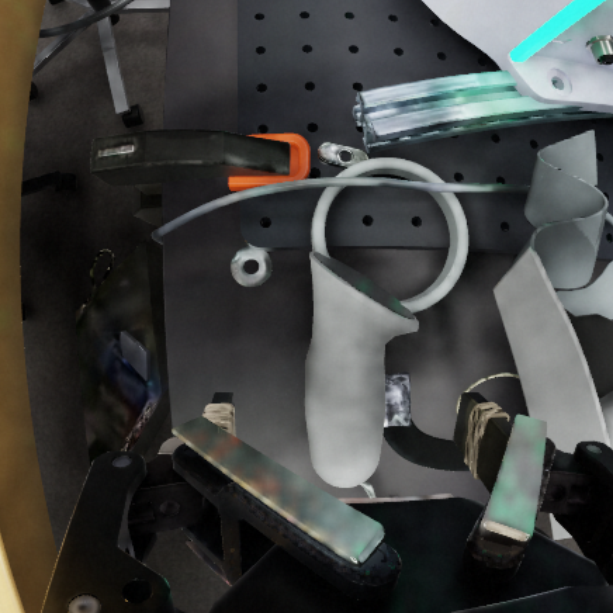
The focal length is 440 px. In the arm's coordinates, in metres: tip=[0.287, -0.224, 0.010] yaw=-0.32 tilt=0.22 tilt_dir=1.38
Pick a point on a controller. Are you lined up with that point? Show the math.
Controller: pixel (352, 349)
Spot straight below the gripper: (339, 394)
Offset right in the picture ≈ 0.005 m
Offset up in the picture ≈ 0.020 m
Picture right, in the arm's axes = (cos(yaw), sin(yaw)) = (cos(-0.32), sin(-0.32)) = (0.949, -0.315)
Picture up, in the arm's axes = (-sin(yaw), cos(yaw)) = (0.315, 0.949)
Move = offset right × picture right + offset up × picture up = 0.005 × (0.949, -0.315) + 0.020 × (0.315, 0.949) = (0.011, 0.017) m
New position = tip + move = (0.287, -0.224) + (0.011, 0.017) = (0.298, -0.207) m
Distance to move = √(0.011² + 0.017²) = 0.02025 m
Lined up (within 0.02 m)? 0.02025 ≥ 0.02, so no
